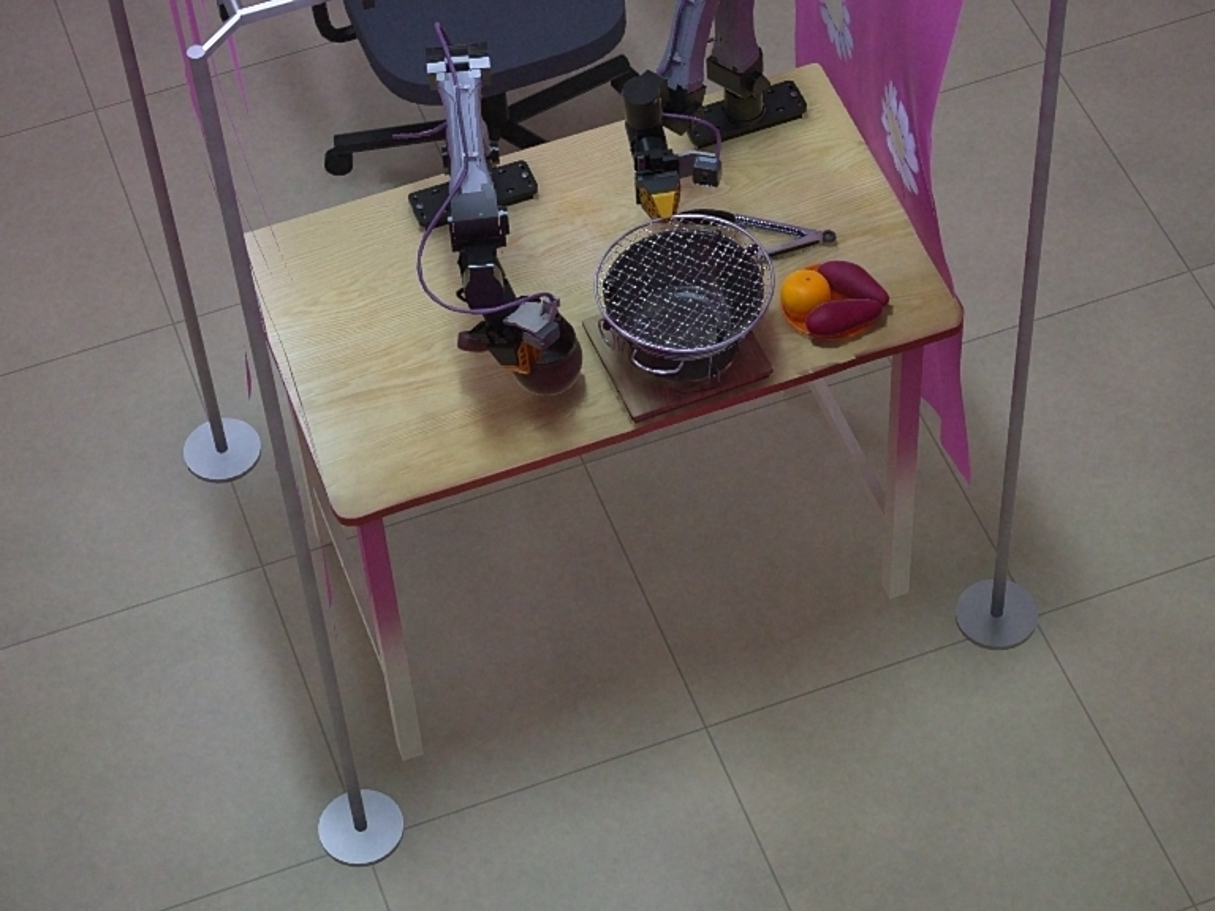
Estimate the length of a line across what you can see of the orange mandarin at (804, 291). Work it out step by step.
Real size ≈ 7.6 cm
Endpoints: (783, 306), (824, 277)
Size in the image = sqrt((824 - 783)^2 + (306 - 277)^2) = 50 px
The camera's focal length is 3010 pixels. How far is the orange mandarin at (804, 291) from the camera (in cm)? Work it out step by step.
Depth = focal length * real size / size in the image = 3010 * 7.6 / 50 = 457.5 cm
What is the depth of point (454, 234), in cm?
431.2
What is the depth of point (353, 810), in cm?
487.0
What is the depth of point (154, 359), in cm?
557.5
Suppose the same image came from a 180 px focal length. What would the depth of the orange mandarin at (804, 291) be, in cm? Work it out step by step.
Depth = focal length * real size / size in the image = 180 * 7.6 / 50 = 27.4 cm
